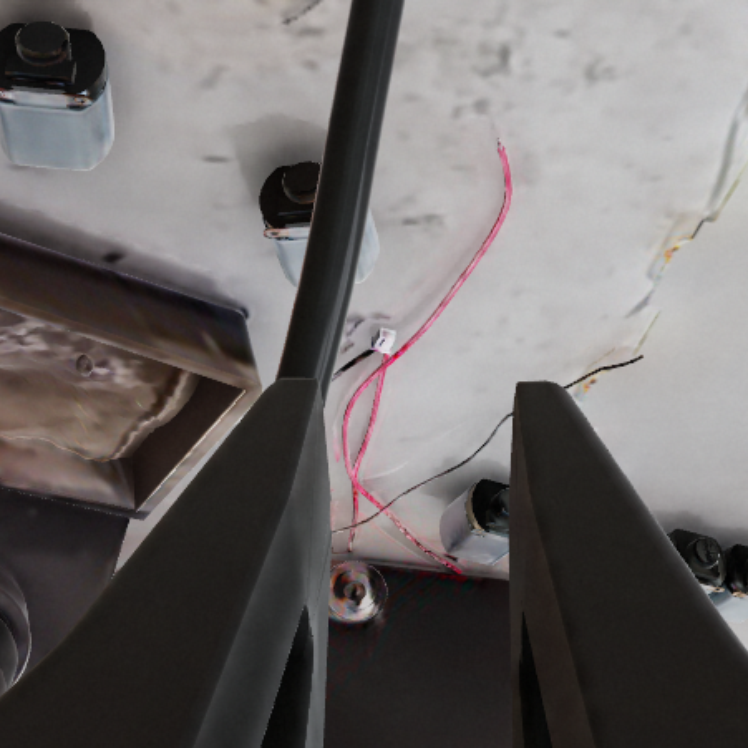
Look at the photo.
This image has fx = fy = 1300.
hand lined up w/ the red wire at pixel (427, 325) to within 50 mm?
Answer:
No
hand lined up w/ pixel (62, 85) to within 30 mm?
Answer:
No
hand lined up w/ the small motor at pixel (65, 121) to within 40 mm?
Answer:
No
hand lined up w/ pixel (317, 342) to within 30 mm?
Answer:
Yes
Identify whether pixel (40, 37) is left or right of the gripper in the image.
Answer:
I'm going with left.
distance from fingertips to the black cable at pixel (339, 198)?
Answer:
About 41 mm from the black cable at pixel (339, 198).
Would a 63 mm advance of the TCP along its approach vector fall short of the red wire at pixel (427, 325)?
Answer:
Yes
